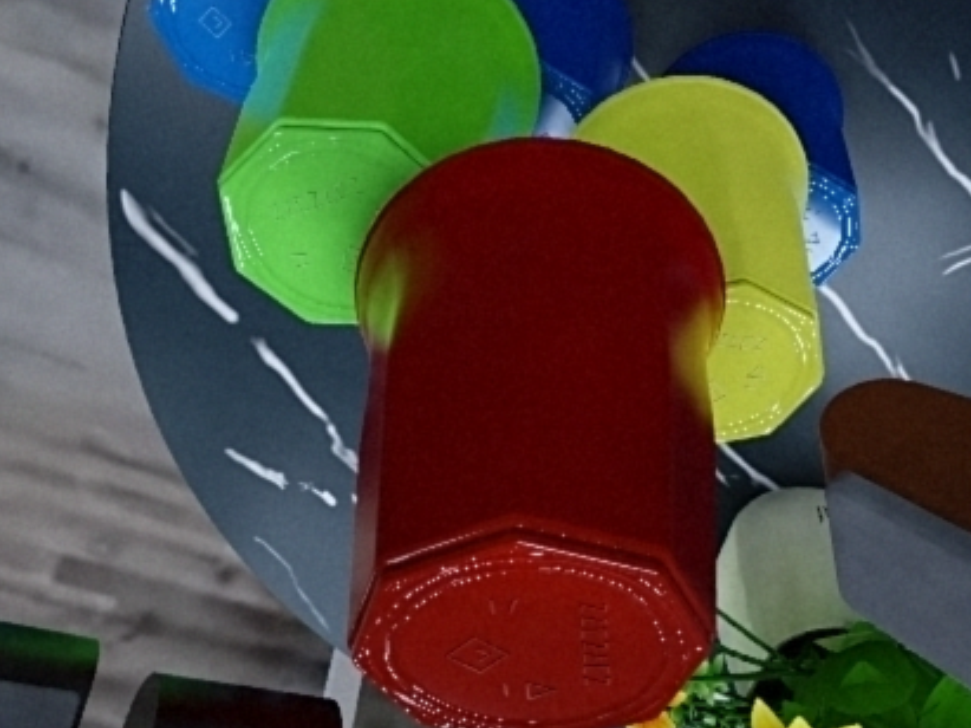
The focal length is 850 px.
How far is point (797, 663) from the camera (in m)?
0.386
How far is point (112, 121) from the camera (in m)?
0.320
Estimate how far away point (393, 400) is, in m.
0.122
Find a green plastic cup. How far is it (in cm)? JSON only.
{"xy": [303, 185], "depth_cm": 16.0}
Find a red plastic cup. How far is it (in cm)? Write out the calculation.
Location: (549, 282)
Edges: (361, 438), (715, 445)
Apparent span = sqrt((715 - 361)^2 + (445 - 438)^2) = 354 px
Physical span ≈ 5.4 cm
Distance from the camera = focal length * physical span / apparent span = 850 * 5.4 / 354 = 13.0 cm
